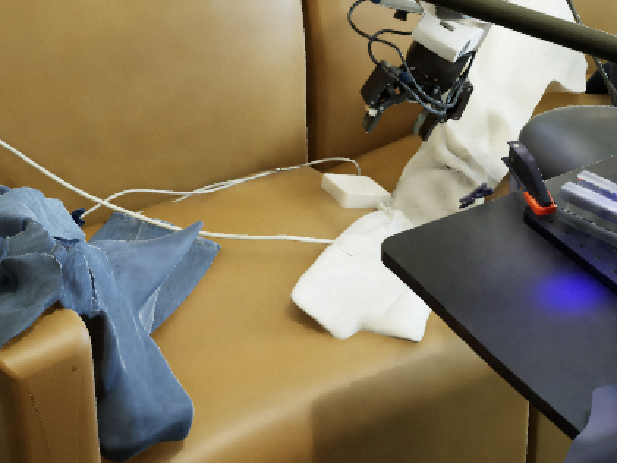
Question: What distance is there between the white power adapter located at 368,188 and the point at 161,57?
Answer: 1.1 feet

Question: Okay, the white power adapter located at 368,188 versus the point at 94,301: which one's closer to the camera?
Answer: the point at 94,301

Question: Now find how far the point at 443,129 is from the point at 94,301.
Answer: 2.5 feet

